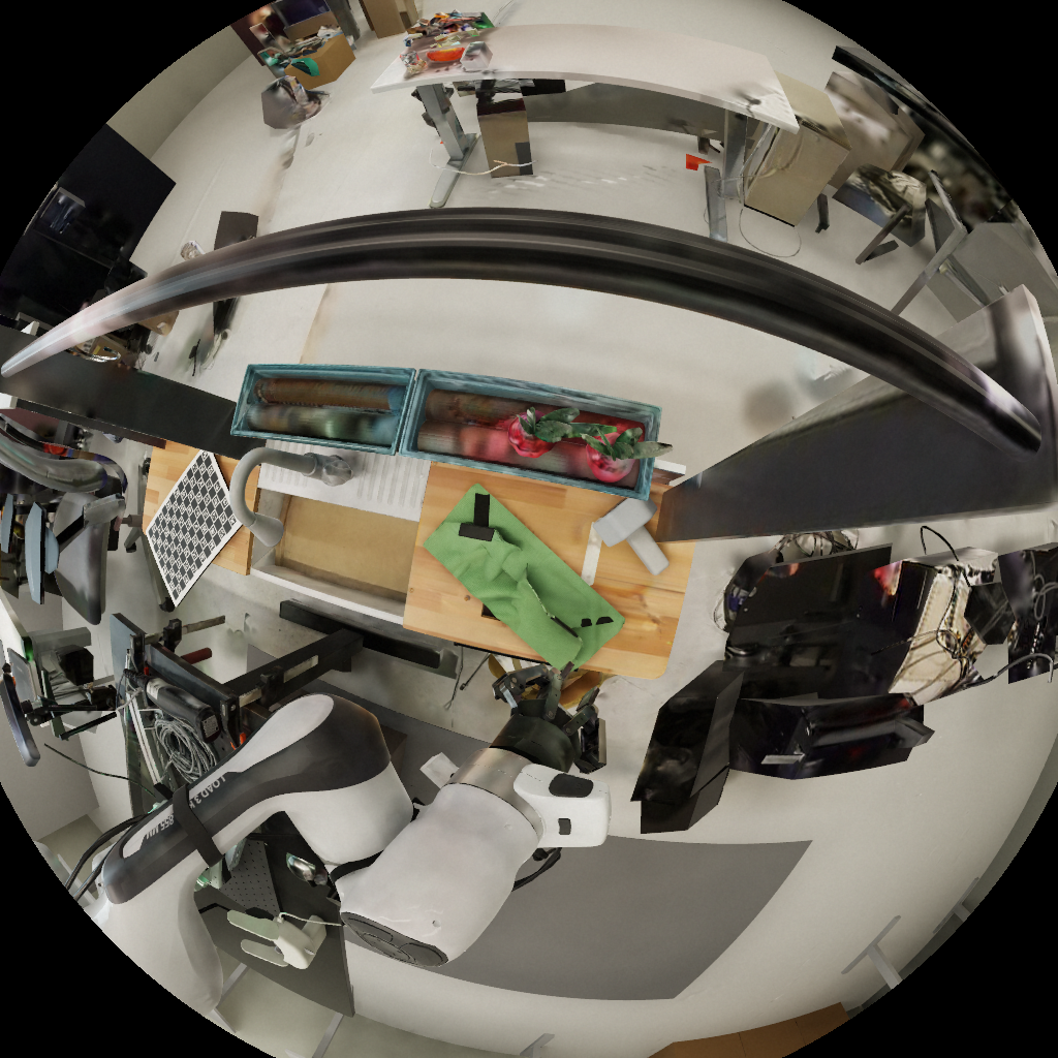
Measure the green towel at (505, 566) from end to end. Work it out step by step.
Real size ≈ 28.9 cm
Endpoints: (448, 514), (597, 651)
Size in the image = √((597 − 448)² + (651 − 514)²) = 202 px
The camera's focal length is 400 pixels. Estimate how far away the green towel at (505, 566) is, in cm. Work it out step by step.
Distance = focal length × real size / size in the image = 400 × 28.9 / 202 = 57.2 cm
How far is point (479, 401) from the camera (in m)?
0.41
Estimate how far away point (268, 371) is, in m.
0.43
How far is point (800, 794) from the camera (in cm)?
105.1
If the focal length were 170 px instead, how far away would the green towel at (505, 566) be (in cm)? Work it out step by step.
Distance = focal length × real size / size in the image = 170 × 28.9 / 202 = 24.3 cm
